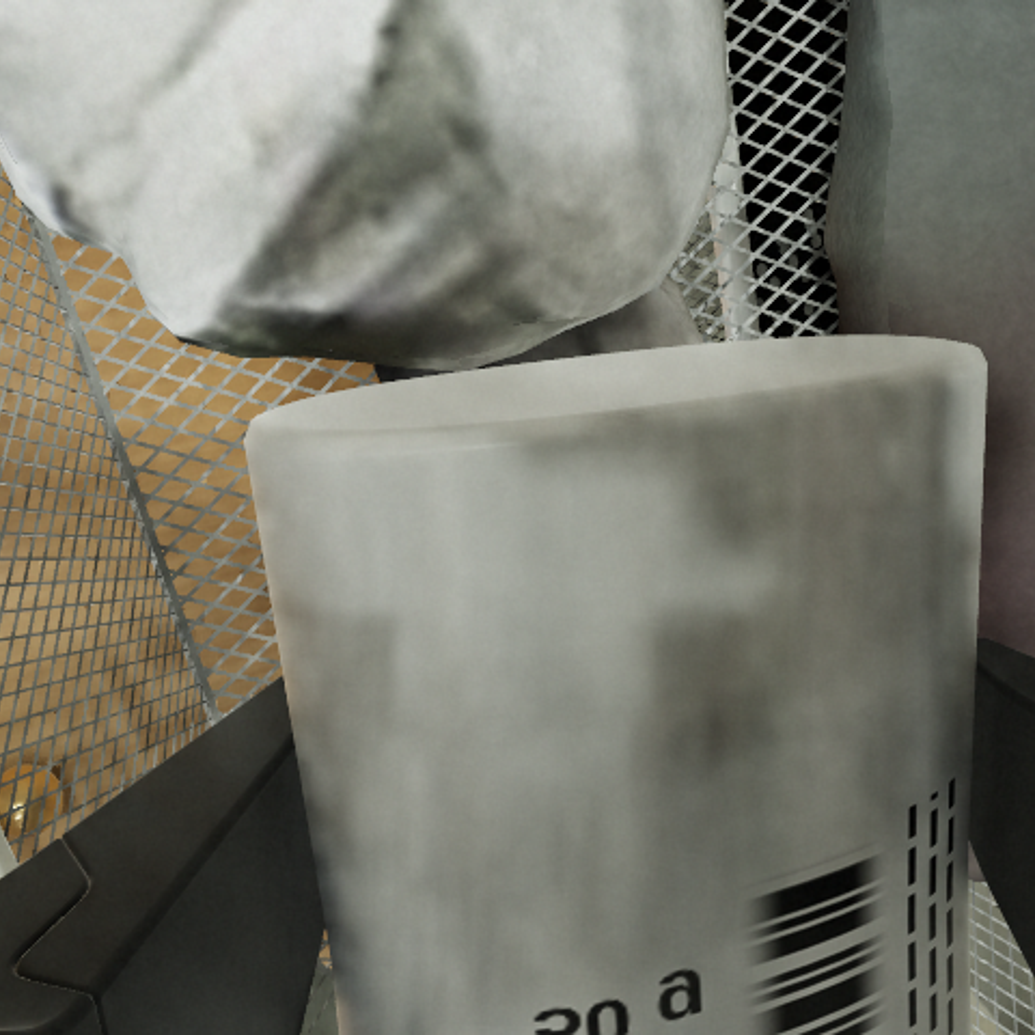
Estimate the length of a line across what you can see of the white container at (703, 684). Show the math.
Real size ≈ 5.2 cm
Edge pixels: (284, 684), (974, 684)
Size in the image = 974 − 284 = 690 px
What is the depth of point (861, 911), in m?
0.090
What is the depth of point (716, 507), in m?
0.077
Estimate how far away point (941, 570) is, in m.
0.088
